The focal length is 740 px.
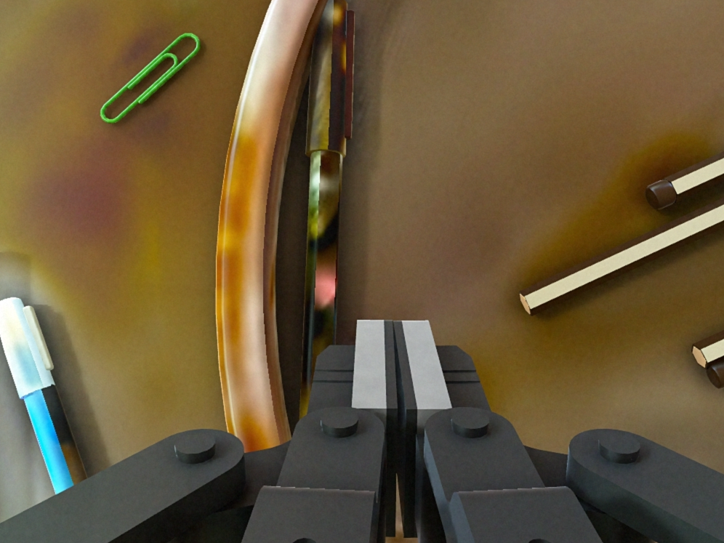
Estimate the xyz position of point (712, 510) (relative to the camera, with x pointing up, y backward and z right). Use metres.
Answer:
(-0.027, -0.083, 0.039)

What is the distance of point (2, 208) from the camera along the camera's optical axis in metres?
0.242

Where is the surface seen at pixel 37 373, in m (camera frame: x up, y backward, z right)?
(-0.031, -0.224, -0.097)

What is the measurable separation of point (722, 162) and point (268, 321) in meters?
0.135

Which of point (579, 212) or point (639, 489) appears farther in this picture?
point (579, 212)

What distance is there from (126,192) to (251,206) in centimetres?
6.3

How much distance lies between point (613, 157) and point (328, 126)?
0.084 metres

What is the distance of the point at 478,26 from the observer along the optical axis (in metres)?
0.226

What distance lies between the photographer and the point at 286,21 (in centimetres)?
20.7

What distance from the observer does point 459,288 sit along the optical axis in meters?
0.215

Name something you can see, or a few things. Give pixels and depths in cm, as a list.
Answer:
- green paper clip [146, 95]: 24.4 cm
- striped pencil [694, 222]: 20.8 cm
- blue pen [67, 472]: 22.0 cm
- dark pen [325, 201]: 20.9 cm

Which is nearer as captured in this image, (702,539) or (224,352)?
(702,539)

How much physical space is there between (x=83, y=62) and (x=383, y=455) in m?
0.201

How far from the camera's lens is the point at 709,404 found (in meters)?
0.208

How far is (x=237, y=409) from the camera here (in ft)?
0.630

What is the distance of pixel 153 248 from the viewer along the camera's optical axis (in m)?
0.238

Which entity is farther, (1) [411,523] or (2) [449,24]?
(2) [449,24]

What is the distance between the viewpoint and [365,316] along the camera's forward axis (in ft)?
0.704
